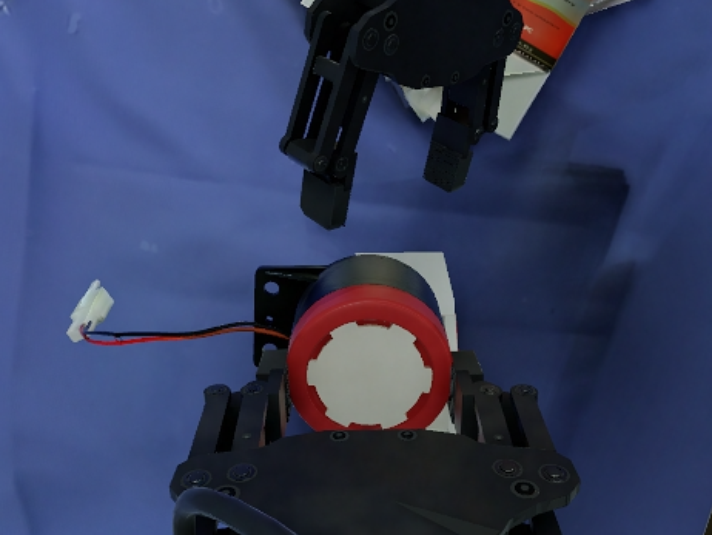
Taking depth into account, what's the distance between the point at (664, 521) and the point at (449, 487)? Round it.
13 inches.
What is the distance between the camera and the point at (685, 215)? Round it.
16 inches.
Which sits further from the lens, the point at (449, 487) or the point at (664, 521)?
The point at (664, 521).
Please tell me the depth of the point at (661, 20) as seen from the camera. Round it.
15 inches.
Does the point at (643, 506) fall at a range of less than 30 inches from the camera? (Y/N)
Y.
